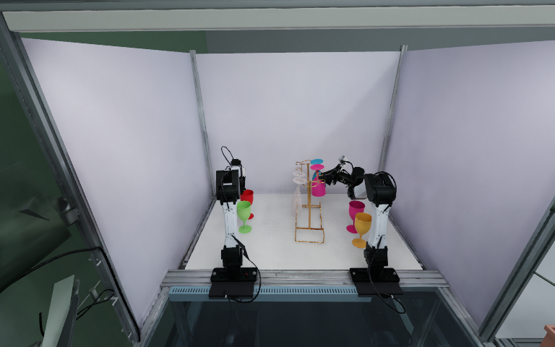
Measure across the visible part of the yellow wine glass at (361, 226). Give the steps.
Actual span ~ 18.5 cm
Endpoints: (359, 247), (364, 212)
Span in the image = sqrt((364 - 359)**2 + (247 - 212)**2) = 35 px
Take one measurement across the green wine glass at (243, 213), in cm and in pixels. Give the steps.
Actual span ~ 18.3 cm
Endpoints: (243, 201), (244, 233)
Span in the image = sqrt((244 - 243)**2 + (233 - 201)**2) = 32 px
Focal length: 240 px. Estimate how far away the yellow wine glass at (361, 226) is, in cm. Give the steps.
Depth = focal length * actual span / span in the image = 240 * 18.5 / 35 = 126.9 cm
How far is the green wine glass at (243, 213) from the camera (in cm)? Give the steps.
Depth = focal length * actual span / span in the image = 240 * 18.3 / 32 = 137.2 cm
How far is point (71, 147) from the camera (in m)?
0.600
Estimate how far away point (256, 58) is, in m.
1.407
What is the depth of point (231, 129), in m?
1.591
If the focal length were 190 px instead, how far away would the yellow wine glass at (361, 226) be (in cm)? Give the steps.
Depth = focal length * actual span / span in the image = 190 * 18.5 / 35 = 100.4 cm
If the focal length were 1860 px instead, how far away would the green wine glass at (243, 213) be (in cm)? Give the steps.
Depth = focal length * actual span / span in the image = 1860 * 18.3 / 32 = 1063.7 cm
